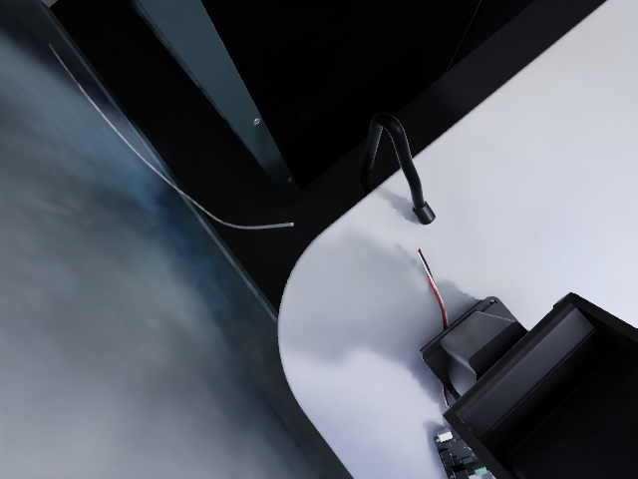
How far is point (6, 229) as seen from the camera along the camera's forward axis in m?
0.202

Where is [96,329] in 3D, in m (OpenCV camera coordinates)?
(-0.129, 0.052, 0.209)

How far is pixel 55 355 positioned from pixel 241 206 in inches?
18.52

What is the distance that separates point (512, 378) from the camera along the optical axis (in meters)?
0.163

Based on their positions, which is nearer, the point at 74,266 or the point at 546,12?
the point at 74,266

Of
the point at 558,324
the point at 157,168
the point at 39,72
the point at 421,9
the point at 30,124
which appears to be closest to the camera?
the point at 558,324

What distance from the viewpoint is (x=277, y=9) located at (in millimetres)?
225

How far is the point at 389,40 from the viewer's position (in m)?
0.362

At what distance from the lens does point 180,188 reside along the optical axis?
61.5 centimetres

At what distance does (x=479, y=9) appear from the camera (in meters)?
0.461

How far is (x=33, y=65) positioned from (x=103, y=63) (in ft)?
0.965

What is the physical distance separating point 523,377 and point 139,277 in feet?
0.898

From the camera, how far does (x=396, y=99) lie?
53.3 cm

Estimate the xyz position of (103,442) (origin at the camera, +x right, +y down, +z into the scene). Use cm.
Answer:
(-9.7, 9.1, 16.3)

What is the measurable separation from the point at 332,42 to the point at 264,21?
8.7 centimetres

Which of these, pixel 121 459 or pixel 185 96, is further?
pixel 185 96

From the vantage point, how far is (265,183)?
0.630 metres

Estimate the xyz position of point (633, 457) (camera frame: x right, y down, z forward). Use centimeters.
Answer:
(9.9, 6.8, 11.4)

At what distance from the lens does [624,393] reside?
13.0 centimetres

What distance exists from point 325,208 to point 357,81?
257 mm

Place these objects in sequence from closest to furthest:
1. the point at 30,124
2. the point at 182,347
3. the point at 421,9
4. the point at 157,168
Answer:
1. the point at 182,347
2. the point at 30,124
3. the point at 421,9
4. the point at 157,168

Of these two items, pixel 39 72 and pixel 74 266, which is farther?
pixel 39 72

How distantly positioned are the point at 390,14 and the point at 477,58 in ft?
1.268
